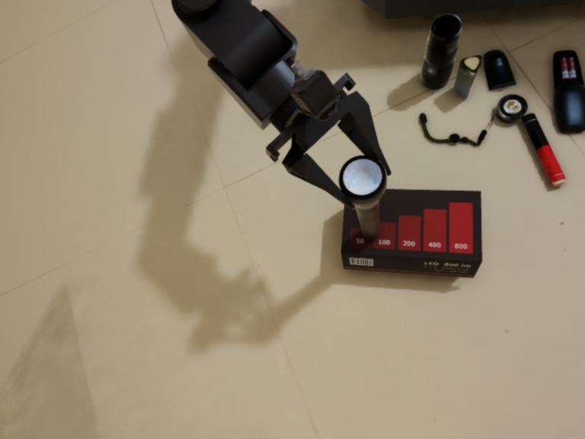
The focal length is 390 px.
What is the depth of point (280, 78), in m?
0.350
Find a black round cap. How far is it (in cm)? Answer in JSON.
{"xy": [509, 113], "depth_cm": 69.2}
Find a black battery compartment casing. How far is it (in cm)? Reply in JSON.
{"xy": [568, 101], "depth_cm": 67.1}
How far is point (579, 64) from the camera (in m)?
0.694
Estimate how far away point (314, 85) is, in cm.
28.3
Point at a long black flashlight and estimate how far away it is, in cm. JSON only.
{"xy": [361, 170], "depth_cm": 39.4}
